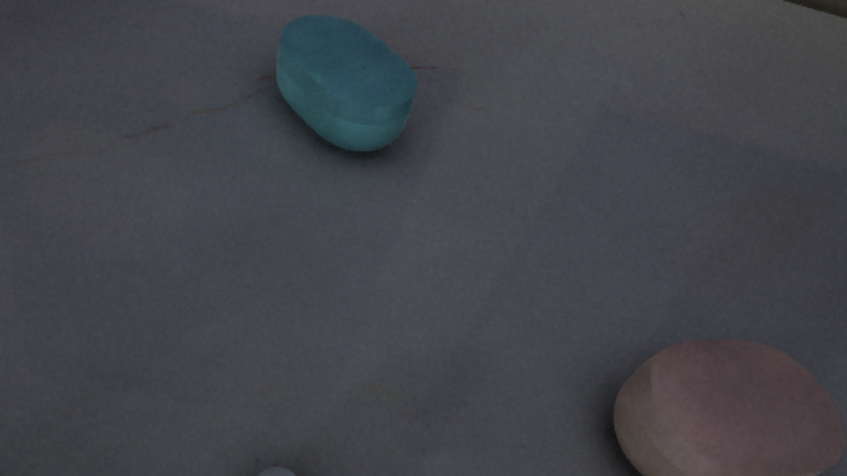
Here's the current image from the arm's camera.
the blue charging case located at column 340, row 56 grip opening	59 mm
farther of the blue charging case located at column 340, row 56 and the pink charging case located at column 766, row 408	The blue charging case
